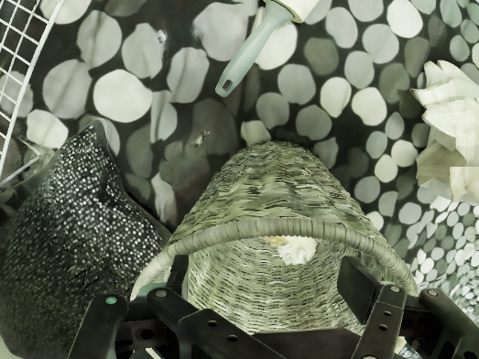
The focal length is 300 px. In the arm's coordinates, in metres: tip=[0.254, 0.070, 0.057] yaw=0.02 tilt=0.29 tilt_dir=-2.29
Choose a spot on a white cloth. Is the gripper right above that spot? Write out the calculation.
White cloth: pixel (468, 133)
Where the gripper would land: (266, 234)
Gap right in the picture ≈ 0.212 m
Gap up in the picture ≈ 0.077 m
Picture right, in the arm's axes = (cos(yaw), sin(yaw)) = (cos(0.02), sin(0.02)) = (1.000, 0.020)
Picture up, in the arm's axes = (-sin(yaw), cos(yaw)) = (-0.020, 1.000)
Move = gap right × picture right + gap up × picture up = 0.212 × (1.000, 0.020) + 0.077 × (-0.020, 1.000) = (0.210, 0.081) m
Goal = tip + move = (0.254, 0.070) + (0.210, 0.081) = (0.464, 0.151) m
Length of the move = √(0.210² + 0.081²) = 0.225 m
Lined up (within 0.02 m)? 0.225 ≥ 0.02, so no
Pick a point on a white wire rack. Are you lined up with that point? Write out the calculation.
White wire rack: pixel (23, 90)
Where the gripper would land: (266, 234)
Gap right in the picture ≈ -0.288 m
Gap up in the picture ≈ 0.088 m
Picture right, in the arm's axes = (cos(yaw), sin(yaw)) = (cos(0.02), sin(0.02)) = (1.000, 0.020)
Picture up, in the arm's axes = (-sin(yaw), cos(yaw)) = (-0.020, 1.000)
Move = gap right × picture right + gap up × picture up = -0.288 × (1.000, 0.020) + 0.088 × (-0.020, 1.000) = (-0.290, 0.082) m
Goal = tip + move = (0.254, 0.070) + (-0.290, 0.082) = (-0.036, 0.152) m
Length of the move = √((-0.290)² + 0.082²) = 0.301 m
Lined up (within 0.02 m)? 0.301 ≥ 0.02, so no
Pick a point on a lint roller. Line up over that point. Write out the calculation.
Lint roller: pixel (283, 8)
Where the gripper would land: (266, 234)
Gap right in the picture ≈ -0.001 m
Gap up in the picture ≈ 0.175 m
Picture right, in the arm's axes = (cos(yaw), sin(yaw)) = (cos(0.02), sin(0.02)) = (1.000, 0.020)
Picture up, in the arm's axes = (-sin(yaw), cos(yaw)) = (-0.020, 1.000)
Move = gap right × picture right + gap up × picture up = -0.001 × (1.000, 0.020) + 0.175 × (-0.020, 1.000) = (-0.004, 0.175) m
Goal = tip + move = (0.254, 0.070) + (-0.004, 0.175) = (0.250, 0.245) m
Length of the move = √((-0.004)² + 0.175²) = 0.175 m
Lined up before moving (within 0.02 m)? 0.175 ≥ 0.02, so no
